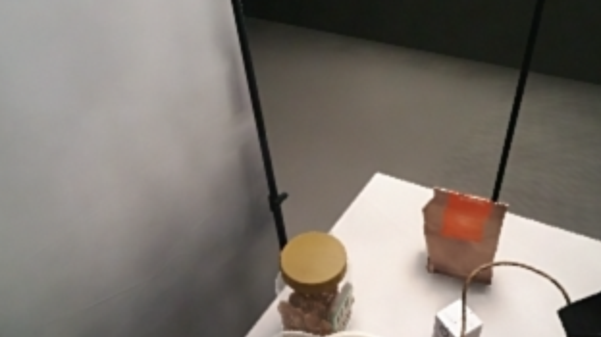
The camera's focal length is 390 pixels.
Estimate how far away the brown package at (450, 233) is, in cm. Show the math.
Actual size ≈ 11.9 cm
Edges: (424, 227), (496, 246)
Apparent size = √((496 − 424)² + (246 − 227)²) = 74 px
Depth = focal length × actual size / apparent size = 390 × 11.9 / 74 = 62.7 cm
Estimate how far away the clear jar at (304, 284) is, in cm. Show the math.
Actual size ≈ 10.8 cm
Edges: (275, 286), (352, 282)
Apparent size = √((352 − 275)² + (286 − 282)²) = 77 px
Depth = focal length × actual size / apparent size = 390 × 10.8 / 77 = 54.7 cm
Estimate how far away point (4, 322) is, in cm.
55.0
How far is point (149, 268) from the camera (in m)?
0.761
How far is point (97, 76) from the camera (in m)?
0.587
